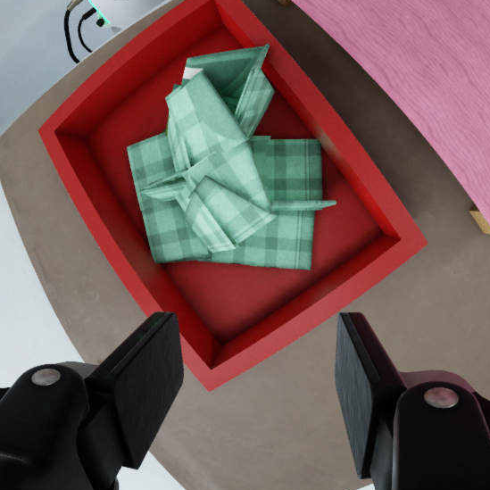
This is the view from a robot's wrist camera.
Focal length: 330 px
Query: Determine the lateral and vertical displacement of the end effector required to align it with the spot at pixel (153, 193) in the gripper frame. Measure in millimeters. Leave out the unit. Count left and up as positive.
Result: (+127, +38)
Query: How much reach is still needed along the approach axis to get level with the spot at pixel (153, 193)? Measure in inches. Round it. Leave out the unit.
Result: 9
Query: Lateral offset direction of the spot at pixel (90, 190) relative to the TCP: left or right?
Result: left
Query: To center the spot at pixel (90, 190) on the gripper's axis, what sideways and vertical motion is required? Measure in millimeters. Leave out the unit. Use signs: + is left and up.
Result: (+221, +42)
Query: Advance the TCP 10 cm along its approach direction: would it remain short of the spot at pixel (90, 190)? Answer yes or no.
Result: Yes.
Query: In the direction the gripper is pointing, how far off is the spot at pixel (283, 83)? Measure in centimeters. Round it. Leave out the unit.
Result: 26
